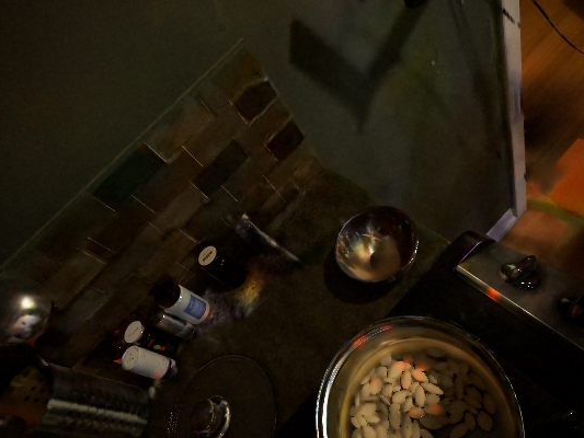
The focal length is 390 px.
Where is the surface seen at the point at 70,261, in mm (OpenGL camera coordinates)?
(-316, -60, -574)

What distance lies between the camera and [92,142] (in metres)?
0.523

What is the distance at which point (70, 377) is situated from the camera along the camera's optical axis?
57.1 centimetres

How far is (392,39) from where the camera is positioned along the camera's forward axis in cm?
72.8

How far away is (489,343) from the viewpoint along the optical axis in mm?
480

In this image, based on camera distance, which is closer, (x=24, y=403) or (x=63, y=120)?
(x=63, y=120)

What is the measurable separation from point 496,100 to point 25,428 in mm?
1184

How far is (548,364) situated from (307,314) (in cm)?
32.4

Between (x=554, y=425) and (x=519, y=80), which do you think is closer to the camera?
(x=554, y=425)

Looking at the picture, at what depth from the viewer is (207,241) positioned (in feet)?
2.283

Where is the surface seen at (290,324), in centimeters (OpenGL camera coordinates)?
(-0.1, -16.8, -62.5)

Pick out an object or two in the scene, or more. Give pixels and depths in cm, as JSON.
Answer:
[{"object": "stove knob", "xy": [517, 277], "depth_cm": 49.7}, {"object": "metal bowl", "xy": [382, 261], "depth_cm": 60.6}, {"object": "silver cooking pot", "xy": [333, 414], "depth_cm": 40.2}]

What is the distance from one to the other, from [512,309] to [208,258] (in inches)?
17.77

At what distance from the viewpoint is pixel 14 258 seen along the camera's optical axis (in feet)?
1.743

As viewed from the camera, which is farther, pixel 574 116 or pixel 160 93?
pixel 574 116

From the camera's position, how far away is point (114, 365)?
71.2 centimetres

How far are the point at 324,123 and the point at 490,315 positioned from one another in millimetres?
429

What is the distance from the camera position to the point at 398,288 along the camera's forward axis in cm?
57.2
